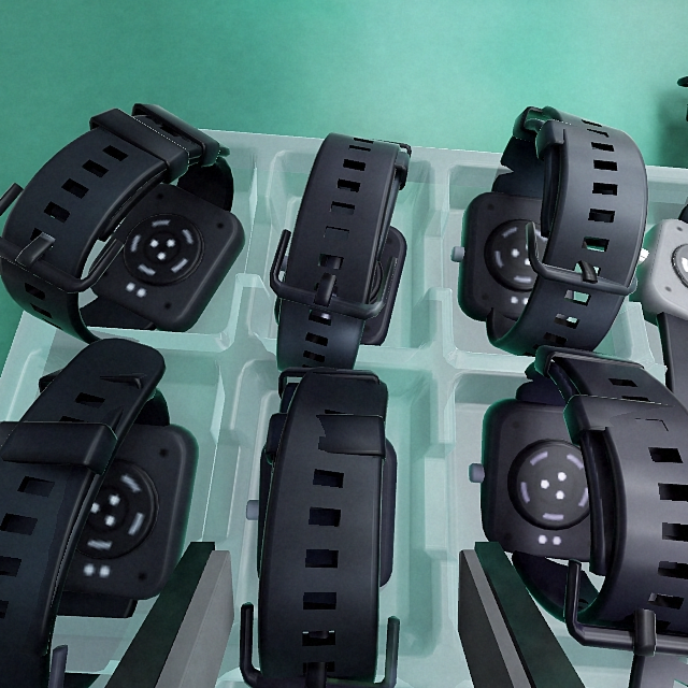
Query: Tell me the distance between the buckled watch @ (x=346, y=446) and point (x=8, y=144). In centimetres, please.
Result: The 3D distance between the buckled watch @ (x=346, y=446) and point (x=8, y=144) comes to 18.2 centimeters.
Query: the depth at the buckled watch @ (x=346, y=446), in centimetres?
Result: The buckled watch @ (x=346, y=446) sits 8.8 centimeters from the camera.
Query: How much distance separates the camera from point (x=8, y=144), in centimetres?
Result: The depth of point (x=8, y=144) is 17.9 centimeters.
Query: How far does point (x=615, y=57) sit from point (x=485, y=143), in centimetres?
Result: The distance separating point (x=485, y=143) and point (x=615, y=57) is roughly 8.3 centimeters.
